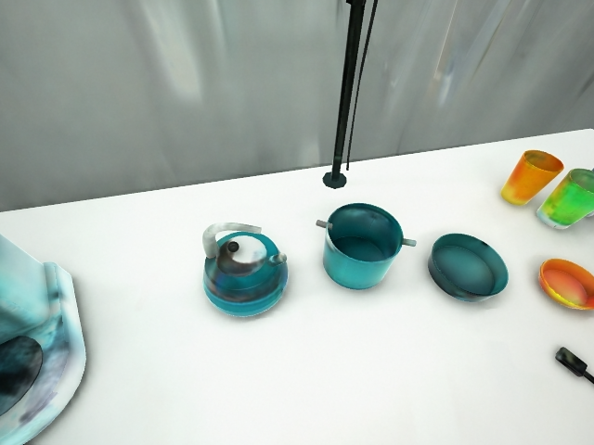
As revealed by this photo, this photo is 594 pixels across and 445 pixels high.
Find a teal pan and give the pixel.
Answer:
(479, 268)

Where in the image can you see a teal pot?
(378,236)

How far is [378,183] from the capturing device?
0.551 m

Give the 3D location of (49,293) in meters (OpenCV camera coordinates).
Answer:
(-0.304, 0.087, 0.352)

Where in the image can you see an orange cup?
(544,167)

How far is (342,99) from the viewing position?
1.374 ft

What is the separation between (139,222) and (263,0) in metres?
0.621

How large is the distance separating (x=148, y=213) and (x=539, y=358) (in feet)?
2.050

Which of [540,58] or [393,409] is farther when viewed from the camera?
[540,58]

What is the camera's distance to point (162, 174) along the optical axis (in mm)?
1035

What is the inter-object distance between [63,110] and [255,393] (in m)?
0.948

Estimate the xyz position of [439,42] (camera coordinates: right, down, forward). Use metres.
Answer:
(0.465, -0.588, 0.864)

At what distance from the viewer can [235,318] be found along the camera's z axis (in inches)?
14.68

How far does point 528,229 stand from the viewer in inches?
18.73

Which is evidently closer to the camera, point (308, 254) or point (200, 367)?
point (200, 367)

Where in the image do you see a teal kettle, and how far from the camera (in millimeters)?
(268, 286), 353 millimeters

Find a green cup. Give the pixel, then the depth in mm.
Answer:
(587, 194), 408 mm

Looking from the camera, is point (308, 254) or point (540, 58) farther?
point (540, 58)

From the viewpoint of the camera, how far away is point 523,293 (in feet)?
1.298

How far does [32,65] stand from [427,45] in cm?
109.9

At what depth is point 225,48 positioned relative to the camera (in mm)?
767

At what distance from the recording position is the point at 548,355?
0.340m

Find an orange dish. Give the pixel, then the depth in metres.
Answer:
[555,276], 0.410 metres
